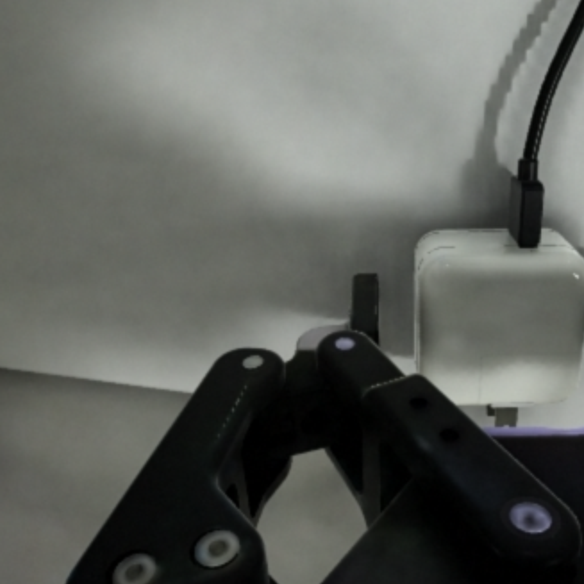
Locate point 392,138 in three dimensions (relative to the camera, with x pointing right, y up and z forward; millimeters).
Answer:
(29, 43, 155)

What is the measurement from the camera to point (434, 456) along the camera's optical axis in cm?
8.1

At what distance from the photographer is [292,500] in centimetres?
22.3

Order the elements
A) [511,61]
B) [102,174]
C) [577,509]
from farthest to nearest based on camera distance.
[102,174] > [511,61] > [577,509]

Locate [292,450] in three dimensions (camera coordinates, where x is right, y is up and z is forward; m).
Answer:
(0.001, -0.032, 0.121)

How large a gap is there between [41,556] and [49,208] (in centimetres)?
15.0

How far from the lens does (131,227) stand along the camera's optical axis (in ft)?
0.580

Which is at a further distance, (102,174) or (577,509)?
(102,174)

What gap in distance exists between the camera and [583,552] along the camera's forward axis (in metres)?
0.072

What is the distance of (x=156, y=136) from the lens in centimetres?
16.4

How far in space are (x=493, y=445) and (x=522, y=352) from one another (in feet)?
0.238

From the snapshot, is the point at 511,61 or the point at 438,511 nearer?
the point at 438,511

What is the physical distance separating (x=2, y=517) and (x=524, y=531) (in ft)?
0.756

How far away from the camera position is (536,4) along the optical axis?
13.5 cm

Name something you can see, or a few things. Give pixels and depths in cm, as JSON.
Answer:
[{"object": "white power adapter", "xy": [475, 352], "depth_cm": 14.8}]

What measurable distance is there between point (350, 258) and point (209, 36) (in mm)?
72

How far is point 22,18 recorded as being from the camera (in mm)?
156

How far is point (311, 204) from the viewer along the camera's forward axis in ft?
0.545
